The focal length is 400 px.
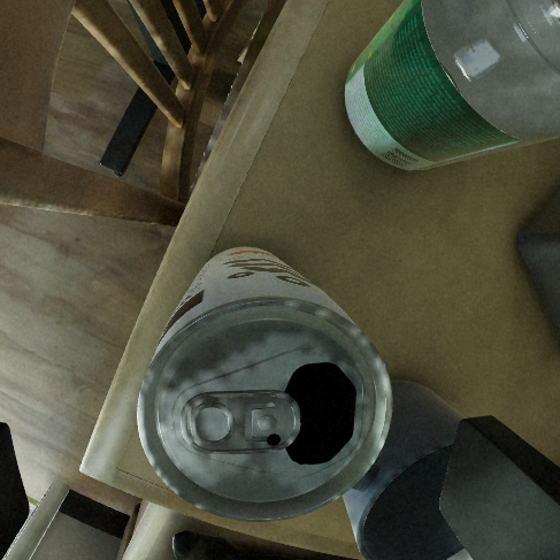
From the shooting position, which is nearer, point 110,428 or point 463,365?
point 110,428

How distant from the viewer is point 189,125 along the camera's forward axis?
16.36 inches

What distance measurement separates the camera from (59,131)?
88.8 centimetres

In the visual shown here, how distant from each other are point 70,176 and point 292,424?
17.8cm

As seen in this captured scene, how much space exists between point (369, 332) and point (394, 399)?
44 millimetres

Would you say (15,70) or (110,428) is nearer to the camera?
(15,70)

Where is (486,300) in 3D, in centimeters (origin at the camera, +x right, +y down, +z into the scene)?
(14.0, 1.4, 24.8)

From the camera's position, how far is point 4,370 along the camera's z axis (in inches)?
37.50

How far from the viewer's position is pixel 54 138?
2.917 feet

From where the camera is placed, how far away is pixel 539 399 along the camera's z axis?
0.268 m

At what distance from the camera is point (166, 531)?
0.567 meters

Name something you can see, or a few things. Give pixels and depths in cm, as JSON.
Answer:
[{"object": "white can", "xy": [275, 422], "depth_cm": 8.1}, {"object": "clear bottle", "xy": [476, 52], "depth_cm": 9.9}]

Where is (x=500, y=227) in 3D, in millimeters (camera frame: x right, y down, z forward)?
(149, -34, 242)

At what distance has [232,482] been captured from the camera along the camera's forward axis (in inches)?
3.29

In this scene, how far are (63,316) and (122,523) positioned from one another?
2.177ft

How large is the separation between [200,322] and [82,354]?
1056mm

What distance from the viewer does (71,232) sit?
0.931 m

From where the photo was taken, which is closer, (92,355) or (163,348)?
(163,348)
